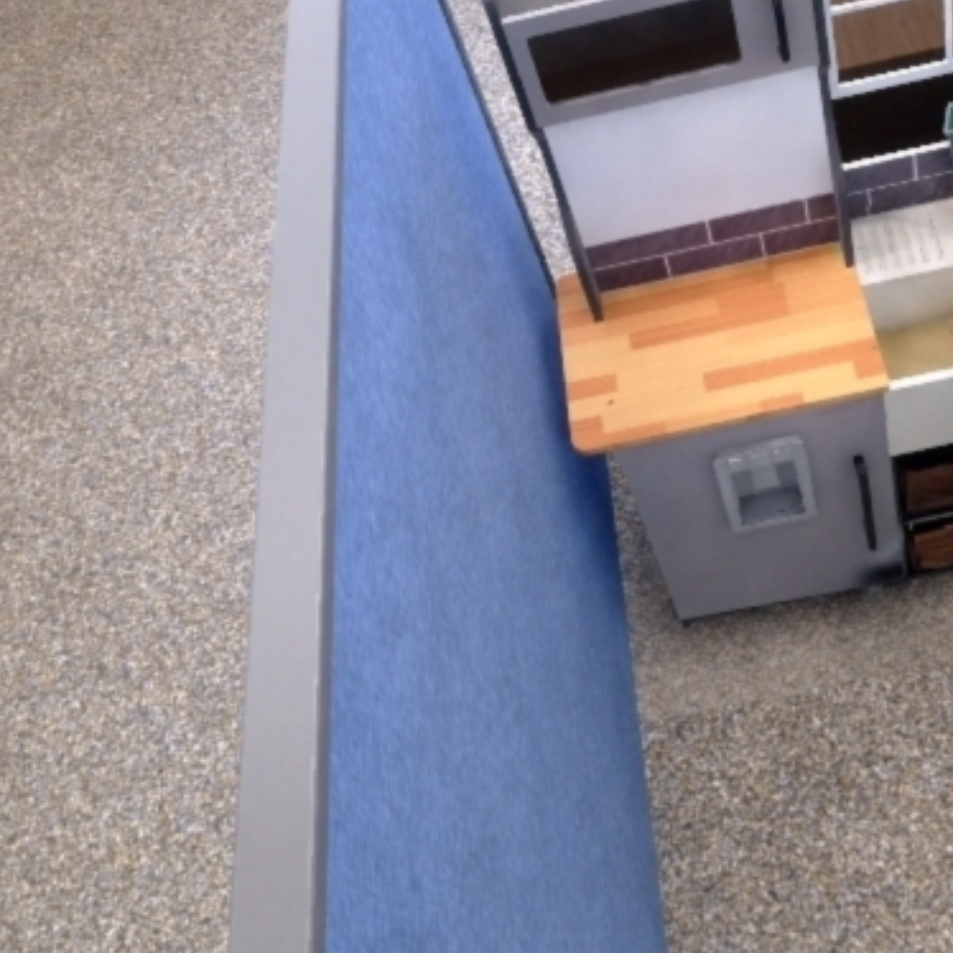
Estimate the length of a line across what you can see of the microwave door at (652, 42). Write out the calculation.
Actual span ~ 32.1 cm
Endpoints: (518, 73), (812, 6)
Span in the image = sqrt((812 - 518)**2 + (73 - 6)**2) = 302 px
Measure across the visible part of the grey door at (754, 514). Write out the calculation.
Actual span ~ 33.5 cm
Endpoints: (650, 537), (893, 485)
Span in the image = sqrt((893 - 650)**2 + (537 - 485)**2) = 249 px
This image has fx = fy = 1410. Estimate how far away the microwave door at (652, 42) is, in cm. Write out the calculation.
Distance from the camera = focal length * actual span / span in the image = 1410 * 32.1 / 302 = 149.9 cm
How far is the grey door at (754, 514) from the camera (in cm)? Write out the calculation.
Distance from the camera = focal length * actual span / span in the image = 1410 * 33.5 / 249 = 189.7 cm
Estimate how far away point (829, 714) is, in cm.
201.8
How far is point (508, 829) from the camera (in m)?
1.143
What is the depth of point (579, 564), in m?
1.795
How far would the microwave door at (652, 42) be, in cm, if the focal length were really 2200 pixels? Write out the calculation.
Distance from the camera = focal length * actual span / span in the image = 2200 * 32.1 / 302 = 233.8 cm
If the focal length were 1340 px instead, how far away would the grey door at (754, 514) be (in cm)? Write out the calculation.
Distance from the camera = focal length * actual span / span in the image = 1340 * 33.5 / 249 = 180.3 cm
